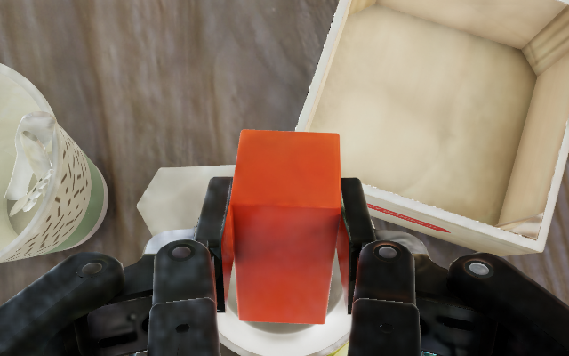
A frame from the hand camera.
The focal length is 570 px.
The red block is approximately 0.03 metres in width.
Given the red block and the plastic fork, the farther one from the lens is the plastic fork.
